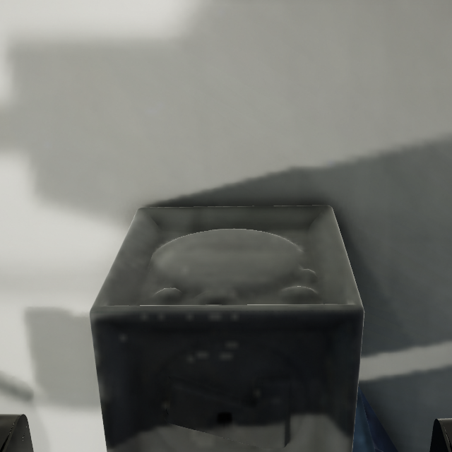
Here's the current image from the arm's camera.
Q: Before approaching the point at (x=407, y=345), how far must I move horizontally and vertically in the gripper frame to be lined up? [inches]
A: Move the gripper 2.1 in right and 0.7 in down.
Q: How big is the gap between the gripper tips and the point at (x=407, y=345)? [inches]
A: 3.0 in away.
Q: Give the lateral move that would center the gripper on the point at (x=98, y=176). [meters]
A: 0.037 m left, approximately.
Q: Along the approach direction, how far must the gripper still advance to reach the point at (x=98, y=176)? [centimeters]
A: 5.1 cm forward.
